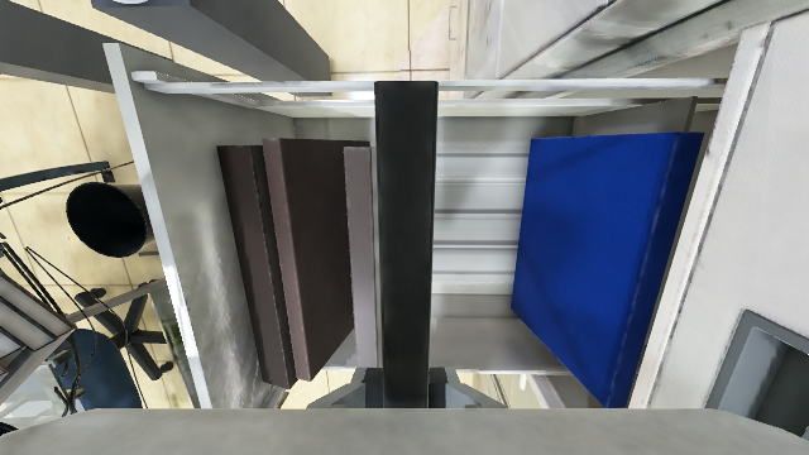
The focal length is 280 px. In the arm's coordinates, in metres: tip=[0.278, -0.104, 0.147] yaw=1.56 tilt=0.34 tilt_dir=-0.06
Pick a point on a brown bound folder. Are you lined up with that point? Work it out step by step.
Brown bound folder: pixel (266, 307)
Going straight down, the gripper lands at: (407, 247)
Error right in the picture ≈ -0.168 m
Error up in the picture ≈ -0.078 m
Picture right, in the arm's axes = (cos(yaw), sin(yaw)) = (cos(1.56), sin(1.56)) = (0.011, 1.000)
Picture up, in the arm's axes = (-sin(yaw), cos(yaw)) = (-1.000, 0.011)
Move = error right * picture right + error up * picture up = -0.168 * (0.011, 1.000) + (-0.078) * (-1.000, 0.011) = (0.076, -0.169) m
New position = tip + move = (0.278, -0.104) + (0.076, -0.169) = (0.354, -0.273) m
Length of the move = sqrt(0.076^2 + (-0.169)^2) = 0.185 m
Lined up (within 0.02 m)? 0.185 >= 0.02, so no
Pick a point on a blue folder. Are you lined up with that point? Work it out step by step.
Blue folder: pixel (594, 238)
Going straight down, the gripper lands at: (407, 247)
Error right in the picture ≈ 0.233 m
Error up in the picture ≈ -0.006 m, ignoring height (the point only appears above the landing spot because of the viewpoint)
Picture right, in the arm's axes = (cos(yaw), sin(yaw)) = (cos(1.56), sin(1.56)) = (0.011, 1.000)
Picture up, in the arm's axes = (-sin(yaw), cos(yaw)) = (-1.000, 0.011)
Move = error right * picture right + error up * picture up = 0.233 * (0.011, 1.000) + (-0.006) * (-1.000, 0.011) = (0.009, 0.233) m
New position = tip + move = (0.278, -0.104) + (0.009, 0.233) = (0.287, 0.129) m
Length of the move = sqrt(0.009^2 + 0.233^2) = 0.233 m
Lined up (within 0.02 m)? 0.233 >= 0.02, so no
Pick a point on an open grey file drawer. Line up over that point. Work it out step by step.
Open grey file drawer: pixel (220, 341)
Going straight down, the gripper lands at: (407, 247)
Error right in the picture ≈ -0.200 m
Error up in the picture ≈ -0.094 m
Picture right, in the arm's axes = (cos(yaw), sin(yaw)) = (cos(1.56), sin(1.56)) = (0.011, 1.000)
Picture up, in the arm's axes = (-sin(yaw), cos(yaw)) = (-1.000, 0.011)
Move = error right * picture right + error up * picture up = -0.200 * (0.011, 1.000) + (-0.094) * (-1.000, 0.011) = (0.092, -0.201) m
New position = tip + move = (0.278, -0.104) + (0.092, -0.201) = (0.370, -0.305) m
Length of the move = sqrt(0.092^2 + (-0.201)^2) = 0.221 m
Lined up already (within 0.02 m)? 0.221 >= 0.02, so no
